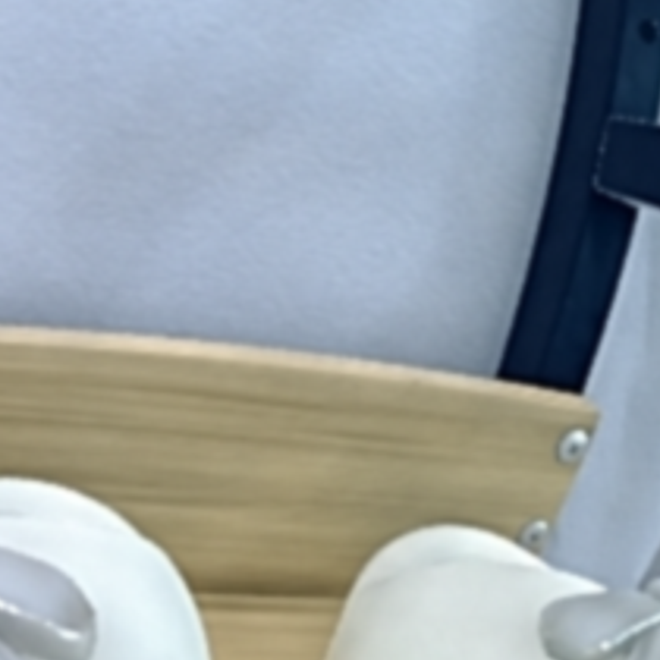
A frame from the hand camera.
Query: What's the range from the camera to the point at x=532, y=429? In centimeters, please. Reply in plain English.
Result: The distance from the camera to the point at x=532, y=429 comes out to 20.3 cm.
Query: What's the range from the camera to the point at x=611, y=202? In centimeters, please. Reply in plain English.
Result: The distance from the camera to the point at x=611, y=202 comes out to 19.9 cm.
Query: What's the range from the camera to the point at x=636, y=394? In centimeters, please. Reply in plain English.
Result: The distance from the camera to the point at x=636, y=394 comes out to 26.6 cm.
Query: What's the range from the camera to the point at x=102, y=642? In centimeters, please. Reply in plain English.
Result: The distance from the camera to the point at x=102, y=642 comes out to 6.7 cm.
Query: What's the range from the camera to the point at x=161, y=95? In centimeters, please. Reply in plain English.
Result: The distance from the camera to the point at x=161, y=95 comes out to 17.9 cm.
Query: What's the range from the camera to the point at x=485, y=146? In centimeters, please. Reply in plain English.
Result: The distance from the camera to the point at x=485, y=146 comes out to 21.2 cm.
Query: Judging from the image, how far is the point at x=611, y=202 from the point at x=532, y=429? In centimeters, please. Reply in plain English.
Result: The point at x=532, y=429 lies at a distance from the point at x=611, y=202 of about 7.7 cm.
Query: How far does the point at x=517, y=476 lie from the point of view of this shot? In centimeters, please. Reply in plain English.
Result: Along the camera's viewing axis, the point at x=517, y=476 is 20.8 cm out.
